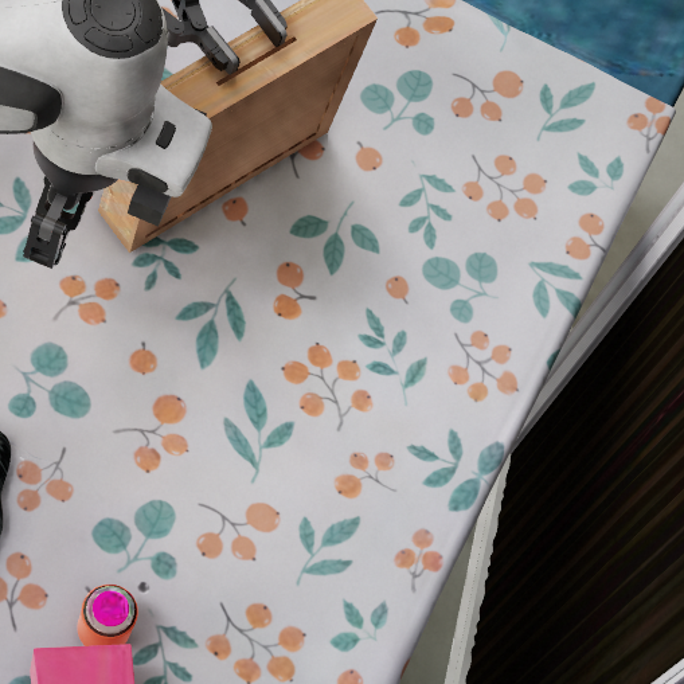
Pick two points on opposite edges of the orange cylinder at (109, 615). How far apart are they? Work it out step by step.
Actual size ~ 4.6 cm
Opposite edges: (80, 615), (138, 615)
Size in pixels = 138 - 80 = 58 px
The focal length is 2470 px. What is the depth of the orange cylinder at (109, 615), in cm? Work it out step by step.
Depth = focal length * actual size / size in pixels = 2470 * 4.6 / 58 = 195.9 cm
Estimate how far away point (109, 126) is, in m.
1.75
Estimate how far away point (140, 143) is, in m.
1.79
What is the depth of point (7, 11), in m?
1.68
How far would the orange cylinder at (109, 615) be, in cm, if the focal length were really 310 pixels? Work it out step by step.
Depth = focal length * actual size / size in pixels = 310 * 4.6 / 58 = 24.6 cm
